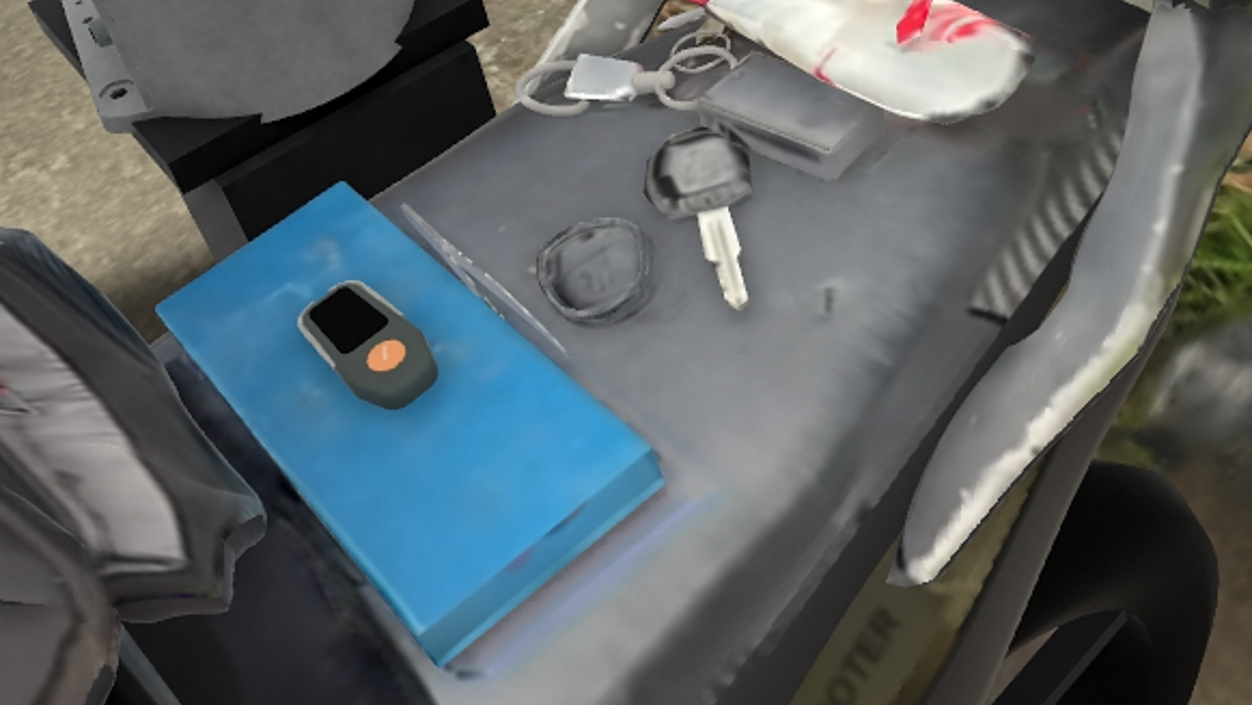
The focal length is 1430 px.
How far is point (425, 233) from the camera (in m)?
0.516
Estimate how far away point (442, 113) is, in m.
0.717
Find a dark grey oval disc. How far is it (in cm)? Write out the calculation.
Location: (569, 274)
Edge pixels: (549, 300), (644, 237)
Span in the image = √((644 − 549)² + (300 − 237)²) = 114 px
Real span ≈ 3.9 cm
Distance = focal length × real span ÷ span in the image = 1430 × 3.9 ÷ 114 = 48.9 cm
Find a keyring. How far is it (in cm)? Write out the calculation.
Location: (628, 80)
Edge pixels: (532, 109), (732, 55)
Span in the image = √((732 − 532)² + (109 − 55)²) = 207 px
Real span ≈ 8.1 cm
Distance = focal length × real span ÷ span in the image = 1430 × 8.1 ÷ 207 = 56.0 cm
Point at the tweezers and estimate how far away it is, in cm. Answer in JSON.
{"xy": [444, 251], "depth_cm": 50.2}
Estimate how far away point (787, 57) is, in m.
0.496
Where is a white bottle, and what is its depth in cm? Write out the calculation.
Location: (925, 31)
Edge pixels: (758, 43), (1032, 43)
Span in the image = 1032 − 758 = 274 px
Real span ≈ 9.4 cm
Distance = focal length × real span ÷ span in the image = 1430 × 9.4 ÷ 274 = 49.1 cm
